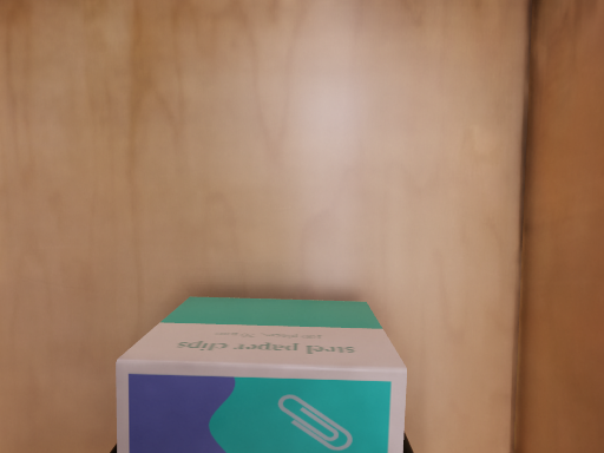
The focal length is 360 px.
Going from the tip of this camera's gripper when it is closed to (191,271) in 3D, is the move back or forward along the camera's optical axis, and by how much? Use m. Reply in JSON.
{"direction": "forward", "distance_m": 0.031}

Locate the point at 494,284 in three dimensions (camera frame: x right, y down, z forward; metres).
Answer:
(0.082, 0.025, 0.151)

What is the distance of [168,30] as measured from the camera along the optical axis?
148 millimetres

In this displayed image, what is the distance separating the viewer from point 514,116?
14.9cm

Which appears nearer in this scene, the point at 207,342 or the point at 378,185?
the point at 207,342

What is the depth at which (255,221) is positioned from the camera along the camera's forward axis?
15.0 cm

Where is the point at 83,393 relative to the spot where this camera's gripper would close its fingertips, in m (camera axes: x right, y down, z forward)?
(-0.084, 0.004, 0.033)

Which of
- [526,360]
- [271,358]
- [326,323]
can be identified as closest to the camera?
[271,358]

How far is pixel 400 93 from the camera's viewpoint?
0.487 feet

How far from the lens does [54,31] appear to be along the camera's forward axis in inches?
5.82

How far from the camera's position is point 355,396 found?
0.281 feet

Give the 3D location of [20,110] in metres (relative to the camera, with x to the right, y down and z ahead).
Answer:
(-0.118, -0.049, 0.149)

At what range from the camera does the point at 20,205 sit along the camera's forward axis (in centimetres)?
15.0

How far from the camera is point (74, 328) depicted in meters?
0.152

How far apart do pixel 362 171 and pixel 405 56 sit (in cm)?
5.1

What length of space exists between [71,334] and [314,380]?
12.2 centimetres

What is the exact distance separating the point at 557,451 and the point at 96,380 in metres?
0.183

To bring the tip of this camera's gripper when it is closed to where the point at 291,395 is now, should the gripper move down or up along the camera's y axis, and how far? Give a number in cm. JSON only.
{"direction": "up", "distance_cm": 2.7}

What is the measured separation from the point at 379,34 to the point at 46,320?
0.608 feet

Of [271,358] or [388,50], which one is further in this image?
[388,50]

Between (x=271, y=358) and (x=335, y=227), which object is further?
(x=335, y=227)

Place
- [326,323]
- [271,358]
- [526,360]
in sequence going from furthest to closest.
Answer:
[526,360], [326,323], [271,358]

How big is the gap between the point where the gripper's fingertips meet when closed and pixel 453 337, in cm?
8.5

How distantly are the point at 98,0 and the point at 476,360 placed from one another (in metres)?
0.219

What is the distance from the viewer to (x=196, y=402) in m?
0.086

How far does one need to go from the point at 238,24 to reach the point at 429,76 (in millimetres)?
82

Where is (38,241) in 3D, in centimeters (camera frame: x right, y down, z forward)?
(-11.2, 0.6, 15.1)
